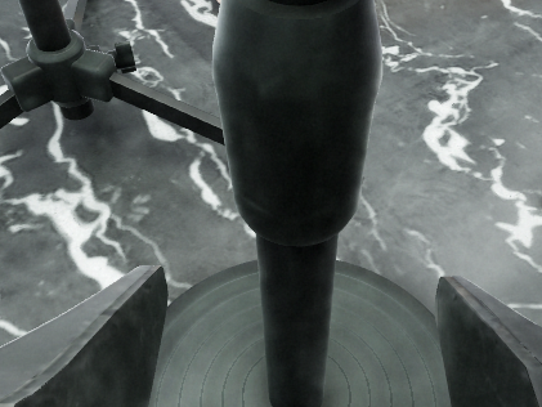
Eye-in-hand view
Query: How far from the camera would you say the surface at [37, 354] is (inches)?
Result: Approximately 3.8in.
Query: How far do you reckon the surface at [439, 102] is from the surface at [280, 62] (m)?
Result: Approximately 0.229m.
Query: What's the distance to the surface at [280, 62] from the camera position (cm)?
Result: Approximately 8.2cm.
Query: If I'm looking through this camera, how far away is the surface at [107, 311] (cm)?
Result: Approximately 11.5cm.
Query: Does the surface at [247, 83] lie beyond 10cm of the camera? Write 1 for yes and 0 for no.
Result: 0
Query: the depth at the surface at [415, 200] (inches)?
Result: Approximately 10.2in.
